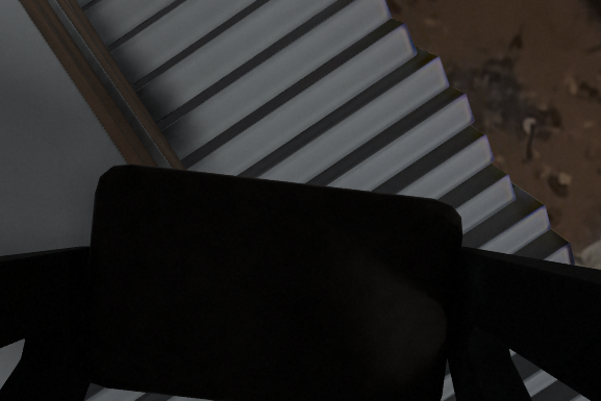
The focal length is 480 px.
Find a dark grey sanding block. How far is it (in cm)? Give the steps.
Position in the image: (280, 309)
Endpoints: (87, 272), (452, 314)
Size in pixels = sqrt((452 - 87)^2 + (314 - 272)^2) = 367 px
Actual size: about 5.3 cm
Distance = focal length * actual size / size in pixels = 480 * 5.3 / 367 = 6.9 cm
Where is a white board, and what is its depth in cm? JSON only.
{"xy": [97, 60], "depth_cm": 14.6}
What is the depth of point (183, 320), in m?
0.07
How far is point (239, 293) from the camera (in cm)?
6.9
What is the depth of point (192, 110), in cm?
17.6
